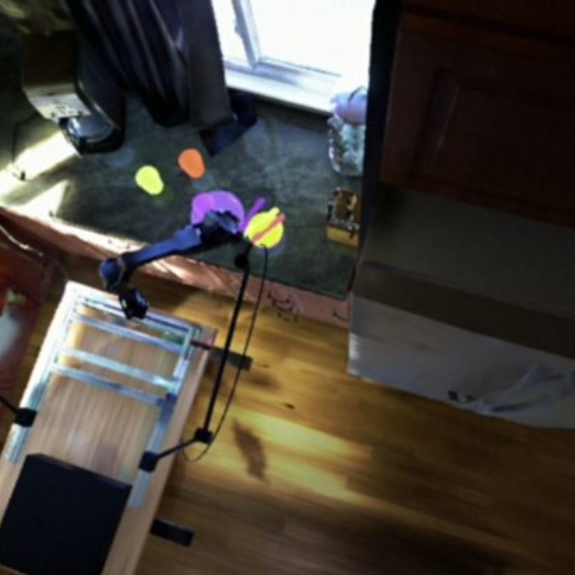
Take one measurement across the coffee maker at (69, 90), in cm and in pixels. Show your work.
Actual span ≈ 27.1 cm
Edges: (39, 111), (105, 67)
Span in the image = √((105 − 39)² + (111 − 67)²) = 79 px
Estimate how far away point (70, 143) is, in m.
1.860
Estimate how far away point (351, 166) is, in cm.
190.8
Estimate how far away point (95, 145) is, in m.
1.982
